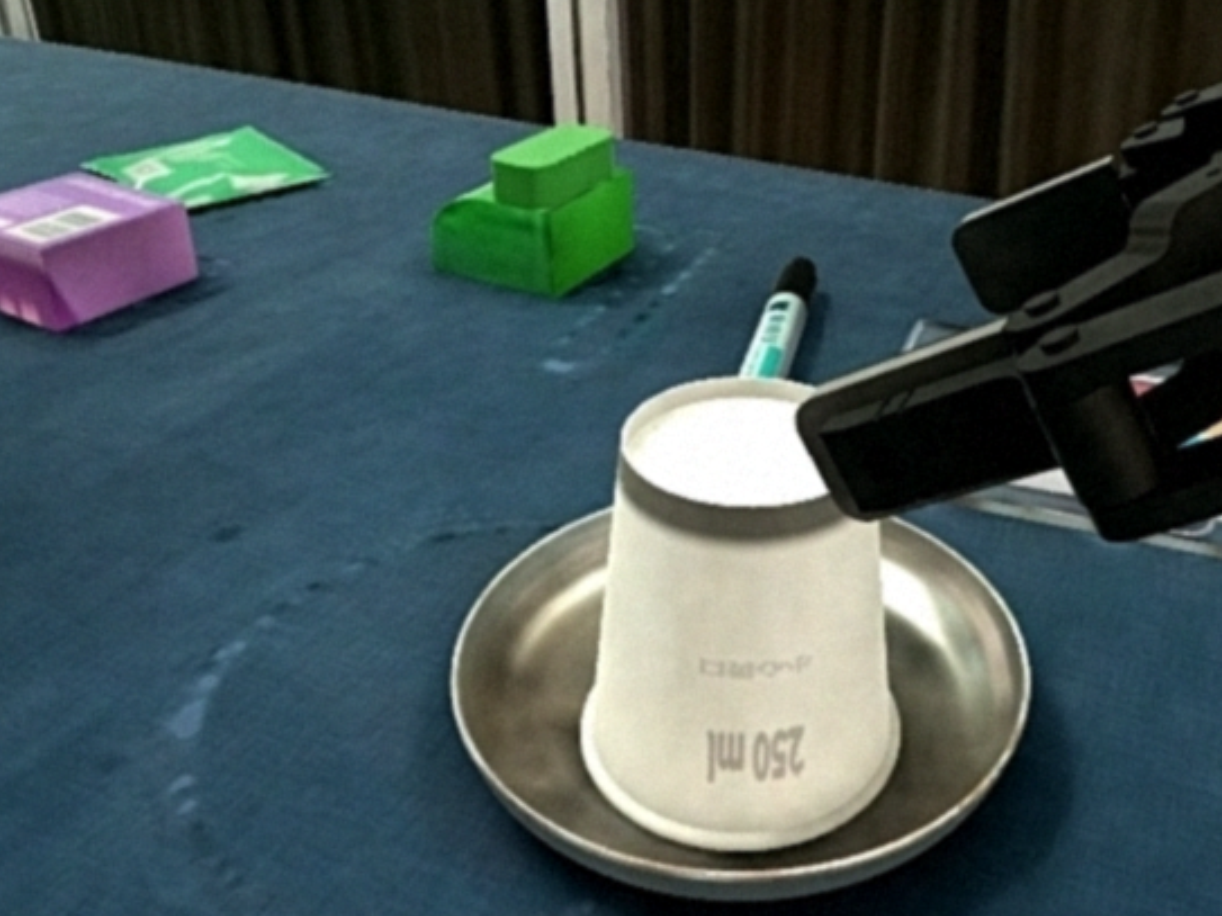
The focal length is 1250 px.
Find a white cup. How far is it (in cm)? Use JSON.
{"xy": [768, 662], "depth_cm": 25.1}
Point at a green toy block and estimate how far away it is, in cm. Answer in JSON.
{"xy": [552, 219], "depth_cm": 50.5}
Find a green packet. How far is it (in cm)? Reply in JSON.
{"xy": [169, 167], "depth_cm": 62.7}
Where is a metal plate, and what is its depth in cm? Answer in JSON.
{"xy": [973, 707], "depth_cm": 30.4}
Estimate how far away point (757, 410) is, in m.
0.284
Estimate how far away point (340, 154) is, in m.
0.681
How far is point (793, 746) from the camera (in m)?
0.260
